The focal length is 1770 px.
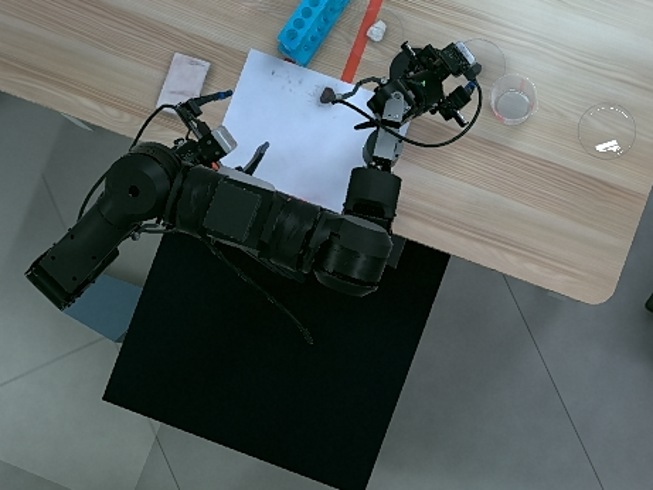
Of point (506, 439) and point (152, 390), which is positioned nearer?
point (152, 390)

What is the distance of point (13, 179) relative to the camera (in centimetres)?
378.0

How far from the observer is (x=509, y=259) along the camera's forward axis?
2922mm

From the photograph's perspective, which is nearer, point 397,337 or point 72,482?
point 397,337

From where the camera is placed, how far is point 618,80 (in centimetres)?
293.3

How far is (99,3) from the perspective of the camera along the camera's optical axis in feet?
9.92

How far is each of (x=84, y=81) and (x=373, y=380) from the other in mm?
731

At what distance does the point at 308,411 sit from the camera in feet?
10.35

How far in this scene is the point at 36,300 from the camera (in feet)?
12.31

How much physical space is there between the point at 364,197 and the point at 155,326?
66.3cm

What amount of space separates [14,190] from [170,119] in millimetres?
885

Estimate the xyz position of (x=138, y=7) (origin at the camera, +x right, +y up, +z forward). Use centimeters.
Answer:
(-32.2, 40.5, 301.8)

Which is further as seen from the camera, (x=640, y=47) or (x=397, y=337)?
(x=397, y=337)

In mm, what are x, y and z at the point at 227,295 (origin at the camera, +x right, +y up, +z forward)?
(-179, -91, 3184)

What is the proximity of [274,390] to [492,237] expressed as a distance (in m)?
0.51

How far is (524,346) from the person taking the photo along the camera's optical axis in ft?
11.98

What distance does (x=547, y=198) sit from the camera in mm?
2926
